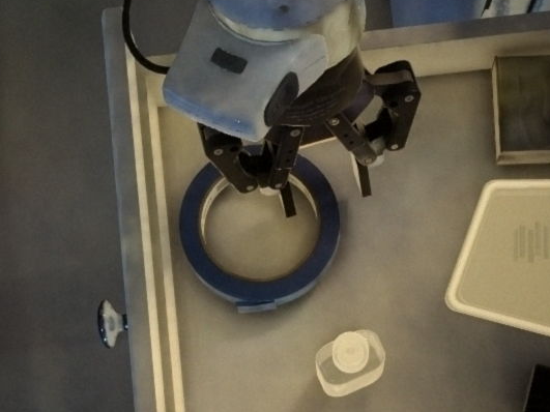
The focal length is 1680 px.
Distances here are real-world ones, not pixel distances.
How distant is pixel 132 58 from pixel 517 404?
34.0 centimetres

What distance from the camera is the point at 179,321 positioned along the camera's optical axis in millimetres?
1132

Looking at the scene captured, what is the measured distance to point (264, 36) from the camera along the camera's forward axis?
92.0 cm

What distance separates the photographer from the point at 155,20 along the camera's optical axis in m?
1.967

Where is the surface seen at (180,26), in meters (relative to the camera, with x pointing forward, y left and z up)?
(1.964, 0.110, 0.210)

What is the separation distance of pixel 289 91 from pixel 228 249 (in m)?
0.234

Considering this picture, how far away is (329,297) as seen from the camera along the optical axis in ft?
3.714

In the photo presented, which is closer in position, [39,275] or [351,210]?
[351,210]

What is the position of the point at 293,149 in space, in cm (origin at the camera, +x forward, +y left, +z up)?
(104.6, -1.2, 3.5)

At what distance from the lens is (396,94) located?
1035 mm

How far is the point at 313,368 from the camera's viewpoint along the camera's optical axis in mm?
1122

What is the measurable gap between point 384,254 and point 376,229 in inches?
0.71

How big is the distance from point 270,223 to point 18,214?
2.711 ft

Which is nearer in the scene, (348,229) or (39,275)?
(348,229)

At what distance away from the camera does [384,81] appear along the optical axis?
40.89 inches

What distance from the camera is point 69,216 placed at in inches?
75.44

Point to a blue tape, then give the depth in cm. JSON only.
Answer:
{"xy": [305, 281], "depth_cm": 110.7}

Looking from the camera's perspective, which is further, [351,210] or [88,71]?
[88,71]
